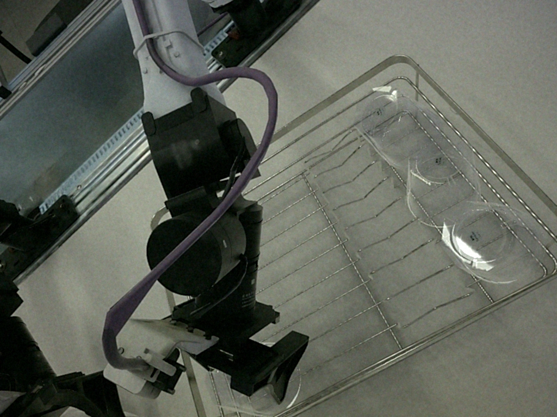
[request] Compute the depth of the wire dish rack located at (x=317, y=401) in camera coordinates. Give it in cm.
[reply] That's 37.8 cm.
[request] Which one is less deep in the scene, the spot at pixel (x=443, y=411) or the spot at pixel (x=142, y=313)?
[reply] The spot at pixel (x=443, y=411), it seems.
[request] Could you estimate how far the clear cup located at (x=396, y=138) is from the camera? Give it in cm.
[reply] I'd estimate 45.2 cm.
